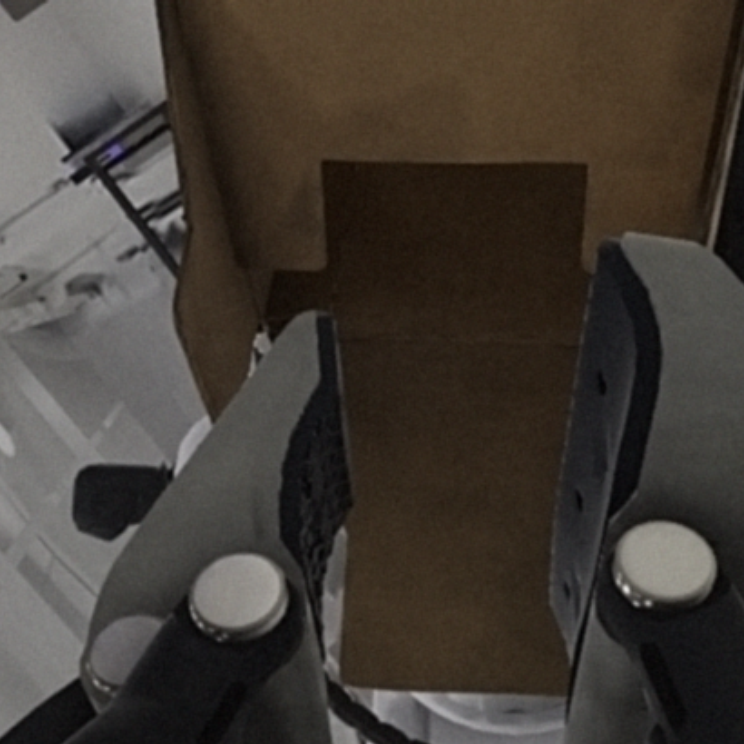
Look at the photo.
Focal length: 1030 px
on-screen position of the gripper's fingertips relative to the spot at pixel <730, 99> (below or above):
Below.
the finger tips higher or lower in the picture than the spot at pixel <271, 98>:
Lower.
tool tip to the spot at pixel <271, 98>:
5.1 cm.
